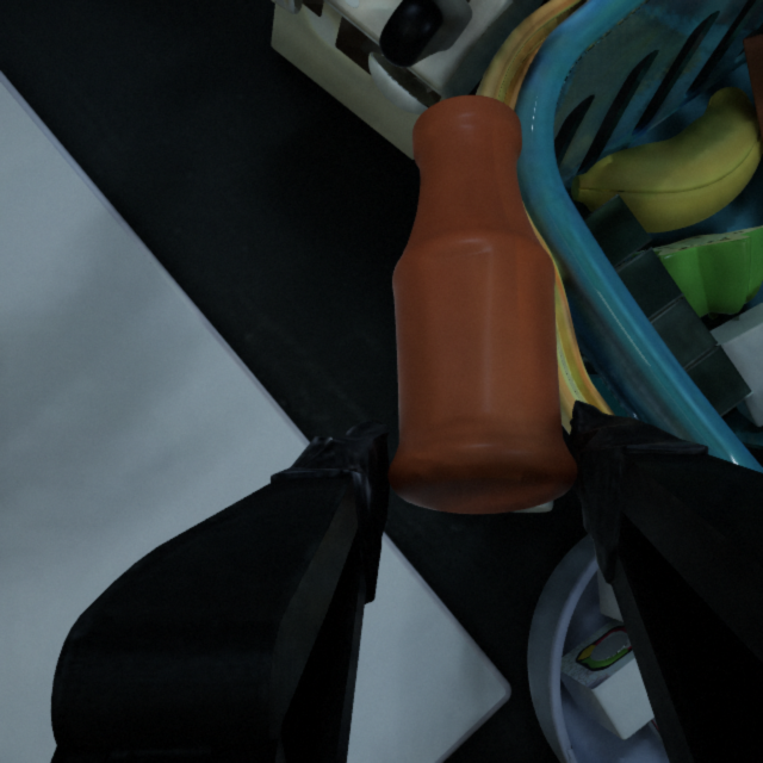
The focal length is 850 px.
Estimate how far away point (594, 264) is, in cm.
21.6
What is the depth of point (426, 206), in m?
0.154
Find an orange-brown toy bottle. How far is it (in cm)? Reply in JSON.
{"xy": [491, 341], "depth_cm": 13.4}
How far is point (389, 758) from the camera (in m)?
0.316
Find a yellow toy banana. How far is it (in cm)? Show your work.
Pixel: (663, 175)
Edges: (657, 141), (703, 220)
Apparent span = √((703 − 657)² + (220 − 141)²) = 91 px
Real span ≈ 3.6 cm
Distance = focal length × real span ÷ apparent span = 850 × 3.6 ÷ 91 = 33.6 cm
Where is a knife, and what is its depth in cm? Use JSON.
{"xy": [417, 30], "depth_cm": 19.0}
